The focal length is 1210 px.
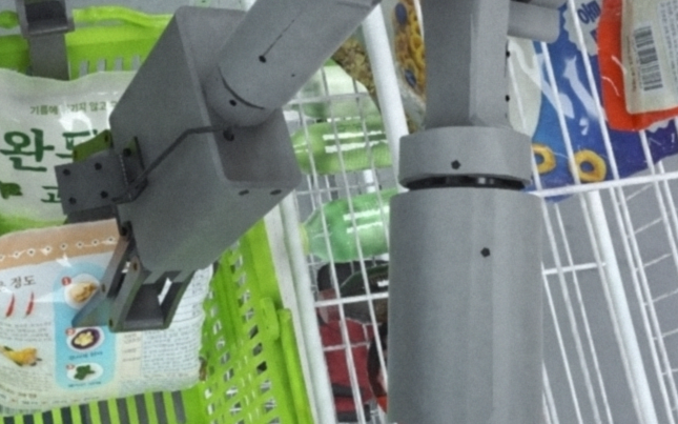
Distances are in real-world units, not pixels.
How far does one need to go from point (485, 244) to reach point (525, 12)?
0.107 m

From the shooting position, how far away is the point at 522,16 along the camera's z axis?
1.602ft

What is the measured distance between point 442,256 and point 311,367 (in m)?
0.479

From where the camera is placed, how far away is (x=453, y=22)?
0.470 meters

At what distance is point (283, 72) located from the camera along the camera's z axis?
51.0cm

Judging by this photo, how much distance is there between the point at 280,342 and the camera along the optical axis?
756 millimetres

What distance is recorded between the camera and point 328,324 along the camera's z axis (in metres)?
1.430

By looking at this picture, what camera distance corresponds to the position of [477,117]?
1.492ft

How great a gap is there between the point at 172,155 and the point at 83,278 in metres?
0.154

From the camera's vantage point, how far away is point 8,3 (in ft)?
5.233

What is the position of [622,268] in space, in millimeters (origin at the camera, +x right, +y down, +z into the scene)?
(386, 77, 1697)

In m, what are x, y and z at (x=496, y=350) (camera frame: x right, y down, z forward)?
(0.055, 0.049, 0.433)

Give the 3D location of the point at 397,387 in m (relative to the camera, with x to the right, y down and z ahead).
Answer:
(0.021, 0.064, 0.445)

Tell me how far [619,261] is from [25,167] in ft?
3.594

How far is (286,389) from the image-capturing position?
0.746 m

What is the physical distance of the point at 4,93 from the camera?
2.474ft
